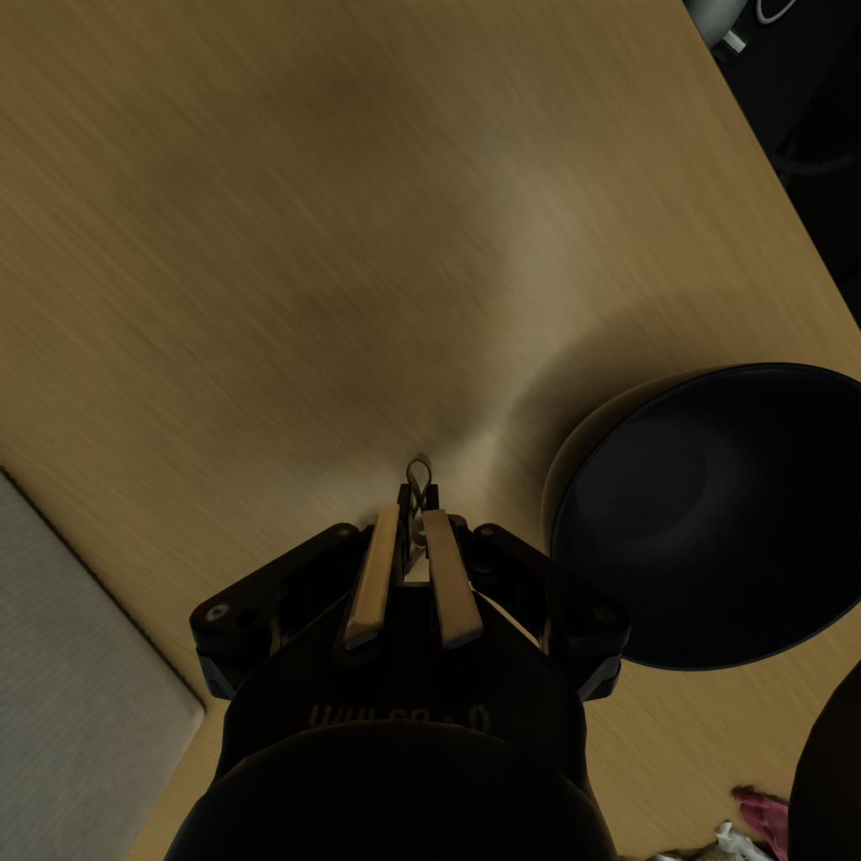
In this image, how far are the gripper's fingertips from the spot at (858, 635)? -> around 380 millimeters
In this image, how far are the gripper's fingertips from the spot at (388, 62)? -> around 229 millimeters
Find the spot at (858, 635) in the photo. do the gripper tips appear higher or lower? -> higher
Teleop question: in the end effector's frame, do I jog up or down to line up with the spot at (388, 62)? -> up
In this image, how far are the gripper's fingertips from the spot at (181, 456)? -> around 175 millimeters
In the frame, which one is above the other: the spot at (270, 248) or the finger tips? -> the spot at (270, 248)
